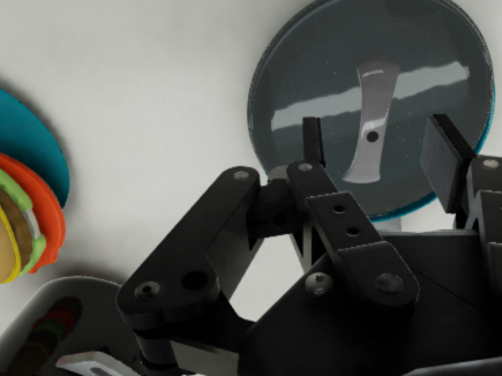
How far left or right of the fingertips is the spot at pixel x=120, y=27, in mm? For the spot at pixel x=120, y=27: 117 mm left.
Find: distance between gripper tips and the spot at pixel x=4, y=186. (Unit: mm) Looks like 191 mm.
What is the depth value of the spot at pixel x=120, y=27, in mm? Approximately 195 mm.
